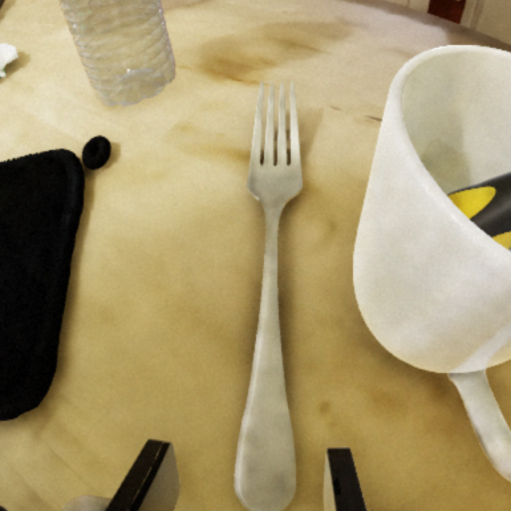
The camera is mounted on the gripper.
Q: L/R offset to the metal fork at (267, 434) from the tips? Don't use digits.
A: right by three millimetres
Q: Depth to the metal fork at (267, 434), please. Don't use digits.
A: one hundred twenty millimetres
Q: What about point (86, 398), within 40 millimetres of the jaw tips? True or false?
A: false
